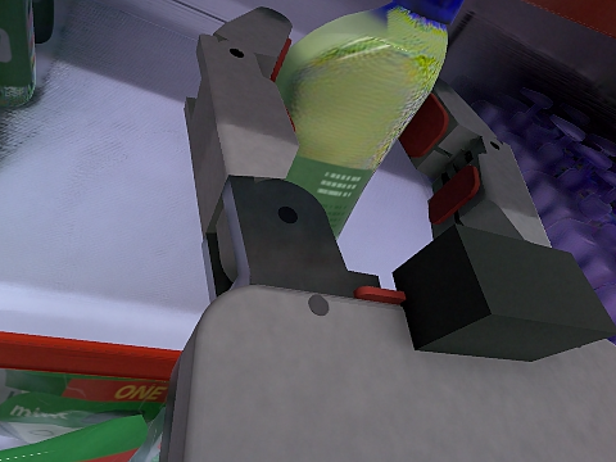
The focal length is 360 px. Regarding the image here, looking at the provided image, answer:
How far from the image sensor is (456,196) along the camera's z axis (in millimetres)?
173

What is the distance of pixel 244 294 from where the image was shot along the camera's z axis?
0.251ft

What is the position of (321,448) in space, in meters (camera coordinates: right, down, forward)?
(0.002, 0.040, 0.066)

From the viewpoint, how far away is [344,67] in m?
0.172

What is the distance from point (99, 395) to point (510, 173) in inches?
15.21

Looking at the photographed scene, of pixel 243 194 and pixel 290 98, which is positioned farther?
pixel 290 98

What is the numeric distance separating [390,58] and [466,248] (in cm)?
12.4

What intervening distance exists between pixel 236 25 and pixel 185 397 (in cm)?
14.7

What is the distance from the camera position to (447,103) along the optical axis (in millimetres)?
199

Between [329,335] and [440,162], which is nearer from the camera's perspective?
[329,335]

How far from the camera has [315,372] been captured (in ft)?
0.242

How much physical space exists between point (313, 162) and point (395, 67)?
0.064 meters

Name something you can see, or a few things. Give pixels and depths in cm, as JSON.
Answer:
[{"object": "purple bottle", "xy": [606, 144], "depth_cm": 46.9}]

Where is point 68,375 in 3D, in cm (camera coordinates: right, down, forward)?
(-22.0, 13.3, 31.0)

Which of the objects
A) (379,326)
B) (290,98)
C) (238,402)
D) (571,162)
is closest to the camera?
(238,402)

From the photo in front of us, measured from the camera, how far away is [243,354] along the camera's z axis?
6.9 centimetres

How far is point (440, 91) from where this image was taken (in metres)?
0.205

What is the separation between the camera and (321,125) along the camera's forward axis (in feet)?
0.625
